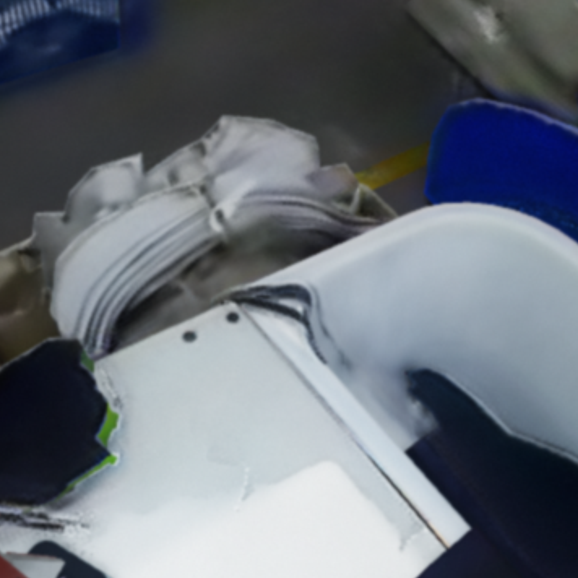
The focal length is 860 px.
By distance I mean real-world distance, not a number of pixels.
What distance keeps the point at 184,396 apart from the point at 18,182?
4.529 feet

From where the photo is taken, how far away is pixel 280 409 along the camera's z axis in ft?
2.283

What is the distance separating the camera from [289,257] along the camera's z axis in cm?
108.6

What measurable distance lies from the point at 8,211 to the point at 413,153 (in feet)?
3.063

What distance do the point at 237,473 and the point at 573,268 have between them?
1.312 feet

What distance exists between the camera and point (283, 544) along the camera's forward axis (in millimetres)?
618

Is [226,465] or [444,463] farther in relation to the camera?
[444,463]

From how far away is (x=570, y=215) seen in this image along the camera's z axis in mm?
1630

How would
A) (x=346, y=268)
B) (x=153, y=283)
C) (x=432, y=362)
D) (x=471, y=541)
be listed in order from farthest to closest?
(x=432, y=362) > (x=153, y=283) > (x=346, y=268) > (x=471, y=541)

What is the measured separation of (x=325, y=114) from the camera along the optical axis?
2.119 meters

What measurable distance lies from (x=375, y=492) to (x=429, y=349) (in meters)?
0.347

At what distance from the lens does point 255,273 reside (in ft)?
3.395

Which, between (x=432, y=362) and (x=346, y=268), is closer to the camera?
(x=346, y=268)

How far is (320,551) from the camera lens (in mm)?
616

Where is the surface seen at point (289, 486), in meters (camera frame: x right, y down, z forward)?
(0.000, 0.147, 0.649)

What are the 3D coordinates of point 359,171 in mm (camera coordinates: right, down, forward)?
(159, -269, 1970)

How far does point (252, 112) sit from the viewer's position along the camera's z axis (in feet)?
6.960

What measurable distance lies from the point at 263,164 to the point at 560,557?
529 millimetres

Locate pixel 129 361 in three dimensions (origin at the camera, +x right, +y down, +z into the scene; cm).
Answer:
(-13.7, 6.2, 72.5)

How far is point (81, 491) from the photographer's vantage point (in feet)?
2.100

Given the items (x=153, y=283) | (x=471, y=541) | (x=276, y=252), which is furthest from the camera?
(x=276, y=252)

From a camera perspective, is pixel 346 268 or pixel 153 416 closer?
pixel 153 416

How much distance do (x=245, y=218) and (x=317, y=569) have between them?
42.2cm
